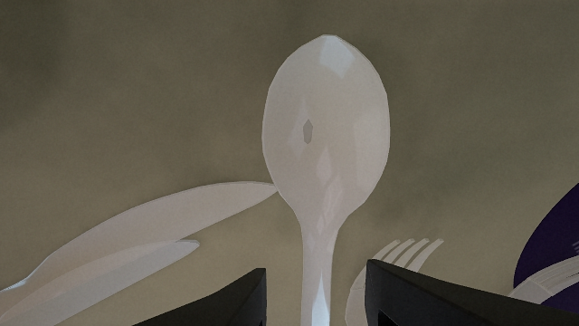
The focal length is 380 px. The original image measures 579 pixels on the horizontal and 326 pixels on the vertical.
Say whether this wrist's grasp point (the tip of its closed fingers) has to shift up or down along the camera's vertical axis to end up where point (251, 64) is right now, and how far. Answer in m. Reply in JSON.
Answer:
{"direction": "up", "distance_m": 0.056}

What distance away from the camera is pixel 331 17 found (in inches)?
3.37

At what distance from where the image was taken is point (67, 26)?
3.15 inches

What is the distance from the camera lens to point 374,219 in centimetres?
12.3

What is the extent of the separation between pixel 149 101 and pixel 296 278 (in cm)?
7.8

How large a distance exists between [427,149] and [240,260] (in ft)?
0.224

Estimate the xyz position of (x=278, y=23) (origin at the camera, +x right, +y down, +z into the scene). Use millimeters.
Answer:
(-3, -31, 85)

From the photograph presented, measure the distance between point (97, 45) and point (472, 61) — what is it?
0.089m

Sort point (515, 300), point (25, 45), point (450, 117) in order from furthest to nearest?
point (450, 117), point (25, 45), point (515, 300)

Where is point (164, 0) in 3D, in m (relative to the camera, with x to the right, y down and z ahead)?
(-0.026, -0.034, 0.079)

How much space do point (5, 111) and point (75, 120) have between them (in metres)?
0.015

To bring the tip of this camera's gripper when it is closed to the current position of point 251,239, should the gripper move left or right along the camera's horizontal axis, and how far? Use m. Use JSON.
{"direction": "left", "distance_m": 0.019}

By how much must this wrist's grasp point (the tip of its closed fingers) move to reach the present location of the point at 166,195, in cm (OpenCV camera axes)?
(-4.2, -2.4, 0.4)

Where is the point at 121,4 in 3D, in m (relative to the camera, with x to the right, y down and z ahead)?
(-0.035, -0.033, 0.079)

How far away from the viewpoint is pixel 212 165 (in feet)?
0.340

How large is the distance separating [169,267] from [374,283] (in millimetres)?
67

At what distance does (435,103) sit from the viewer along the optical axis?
3.98 inches

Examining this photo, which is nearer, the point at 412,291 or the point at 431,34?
the point at 412,291

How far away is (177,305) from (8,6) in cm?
10.1

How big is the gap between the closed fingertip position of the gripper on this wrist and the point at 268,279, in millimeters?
33

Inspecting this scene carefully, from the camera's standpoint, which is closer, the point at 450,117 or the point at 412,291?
the point at 412,291

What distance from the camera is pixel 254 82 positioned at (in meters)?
0.092

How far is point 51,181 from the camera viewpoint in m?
0.100

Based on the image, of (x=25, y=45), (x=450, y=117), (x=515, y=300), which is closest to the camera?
(x=515, y=300)

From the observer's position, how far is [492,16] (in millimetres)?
90

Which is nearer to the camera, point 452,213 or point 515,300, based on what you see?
point 515,300

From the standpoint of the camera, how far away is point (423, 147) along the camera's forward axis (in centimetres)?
10.9
